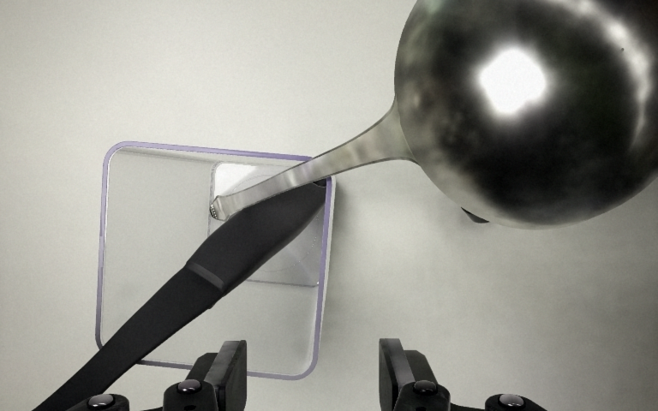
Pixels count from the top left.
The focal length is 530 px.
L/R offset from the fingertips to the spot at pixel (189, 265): left 7.1 centimeters
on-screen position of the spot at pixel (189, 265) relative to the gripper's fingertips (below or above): above
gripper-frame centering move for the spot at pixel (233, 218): left 5.2 centimeters; up 3.2 centimeters
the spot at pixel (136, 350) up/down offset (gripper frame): down 2.1 centimeters
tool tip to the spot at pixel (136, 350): 11.2 centimeters
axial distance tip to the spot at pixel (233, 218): 14.6 centimeters
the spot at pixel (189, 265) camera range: 28.9 centimeters
